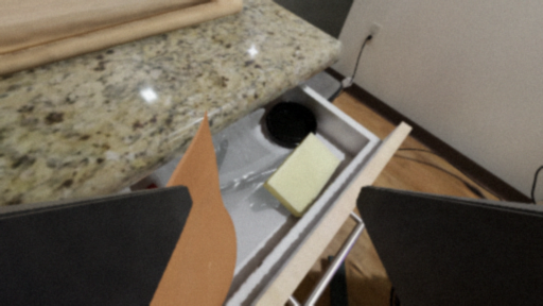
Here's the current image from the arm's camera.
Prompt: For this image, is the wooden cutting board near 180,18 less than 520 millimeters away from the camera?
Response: yep

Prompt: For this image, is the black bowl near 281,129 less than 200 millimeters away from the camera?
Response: nope

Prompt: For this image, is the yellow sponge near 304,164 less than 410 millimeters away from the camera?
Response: yep

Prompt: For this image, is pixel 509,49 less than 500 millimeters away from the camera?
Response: nope

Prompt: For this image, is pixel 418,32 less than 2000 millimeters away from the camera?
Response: yep

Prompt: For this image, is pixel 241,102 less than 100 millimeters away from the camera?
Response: nope

